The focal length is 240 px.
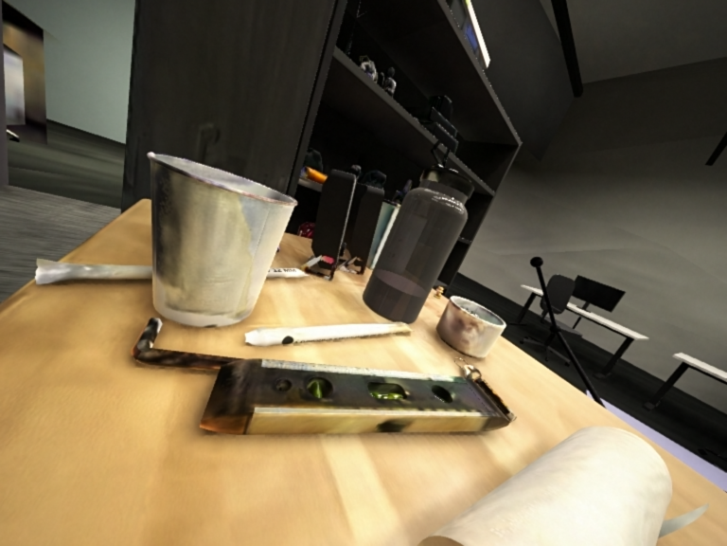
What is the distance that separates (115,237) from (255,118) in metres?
0.539

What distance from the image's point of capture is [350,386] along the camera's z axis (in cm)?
17.3

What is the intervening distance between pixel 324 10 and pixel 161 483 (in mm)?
958

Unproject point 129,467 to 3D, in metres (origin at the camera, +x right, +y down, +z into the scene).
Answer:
(-0.103, 0.085, 0.106)

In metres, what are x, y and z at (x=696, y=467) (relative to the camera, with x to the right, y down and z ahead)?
(0.859, 0.502, 0.625)

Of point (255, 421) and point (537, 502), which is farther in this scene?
point (255, 421)

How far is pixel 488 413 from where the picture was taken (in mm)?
197

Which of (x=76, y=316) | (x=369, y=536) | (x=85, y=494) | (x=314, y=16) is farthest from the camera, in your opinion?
(x=314, y=16)

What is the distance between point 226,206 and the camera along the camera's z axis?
16.0cm

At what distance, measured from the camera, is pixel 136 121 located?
0.542 metres

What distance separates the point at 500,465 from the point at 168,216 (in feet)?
0.966

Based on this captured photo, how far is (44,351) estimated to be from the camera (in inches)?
5.42

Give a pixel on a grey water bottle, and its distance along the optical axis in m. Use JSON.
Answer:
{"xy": [398, 281], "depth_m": 0.323}

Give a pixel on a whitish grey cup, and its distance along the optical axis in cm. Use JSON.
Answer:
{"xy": [243, 217], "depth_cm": 16.8}

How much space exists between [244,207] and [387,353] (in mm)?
198

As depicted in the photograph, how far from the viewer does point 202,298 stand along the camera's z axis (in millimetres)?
185

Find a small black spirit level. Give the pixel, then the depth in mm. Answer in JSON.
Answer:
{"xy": [342, 399], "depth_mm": 160}

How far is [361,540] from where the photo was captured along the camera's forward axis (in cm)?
11.2

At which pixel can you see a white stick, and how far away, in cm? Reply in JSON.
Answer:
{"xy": [257, 336], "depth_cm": 20.2}

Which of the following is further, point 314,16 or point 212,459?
point 314,16

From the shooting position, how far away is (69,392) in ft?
0.406
